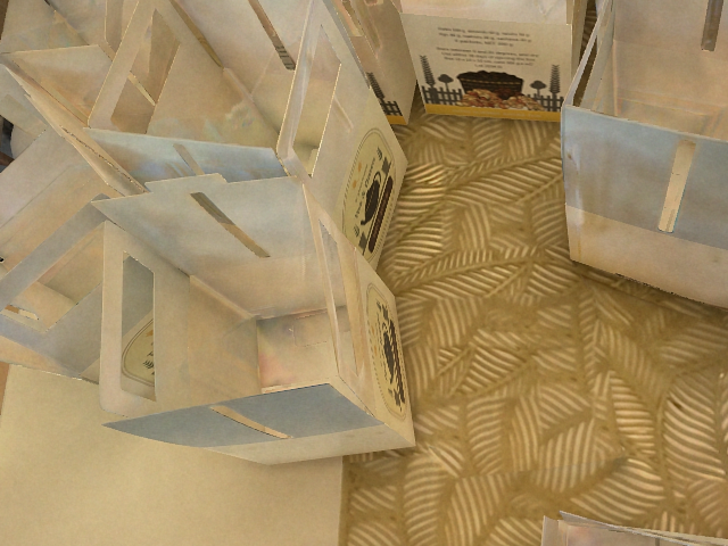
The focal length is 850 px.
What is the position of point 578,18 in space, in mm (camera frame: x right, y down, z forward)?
(131, -156, 522)

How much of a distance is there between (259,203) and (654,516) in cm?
29.1

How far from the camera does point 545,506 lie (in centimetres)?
50.8

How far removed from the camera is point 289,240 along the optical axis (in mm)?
457

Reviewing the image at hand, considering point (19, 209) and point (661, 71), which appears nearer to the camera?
point (661, 71)

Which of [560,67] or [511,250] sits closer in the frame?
[560,67]

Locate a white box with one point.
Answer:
(251, 346)

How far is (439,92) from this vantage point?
575mm

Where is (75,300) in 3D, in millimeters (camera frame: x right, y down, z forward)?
(-207, 20, 612)

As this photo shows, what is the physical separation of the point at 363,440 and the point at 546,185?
0.212 m

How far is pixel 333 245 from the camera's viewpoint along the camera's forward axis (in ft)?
1.540

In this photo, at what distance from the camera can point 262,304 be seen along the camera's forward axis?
56.1 cm

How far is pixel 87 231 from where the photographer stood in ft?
1.372

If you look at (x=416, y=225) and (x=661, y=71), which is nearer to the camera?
(x=661, y=71)

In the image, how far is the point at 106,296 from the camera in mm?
389

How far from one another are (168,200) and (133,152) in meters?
0.047

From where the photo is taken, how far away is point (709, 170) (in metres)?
0.357

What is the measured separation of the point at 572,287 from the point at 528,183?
78mm
